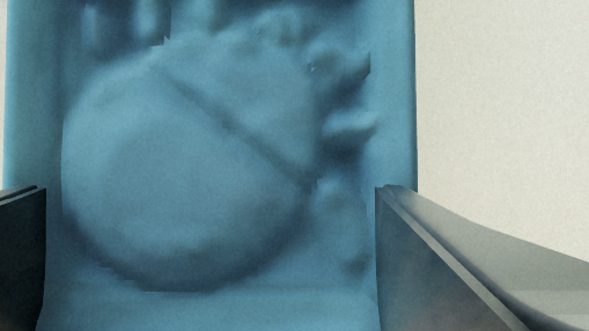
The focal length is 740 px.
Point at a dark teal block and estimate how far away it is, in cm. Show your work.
Pixel: (164, 65)
Edges: (3, 141), (417, 141)
Span in the image = 417 - 3 = 414 px
True span ≈ 5.4 cm
Depth = focal length · true span / span in the image = 740 · 5.4 / 414 = 9.7 cm
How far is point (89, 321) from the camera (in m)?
0.096
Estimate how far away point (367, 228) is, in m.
0.098
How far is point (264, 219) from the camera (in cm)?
9.7
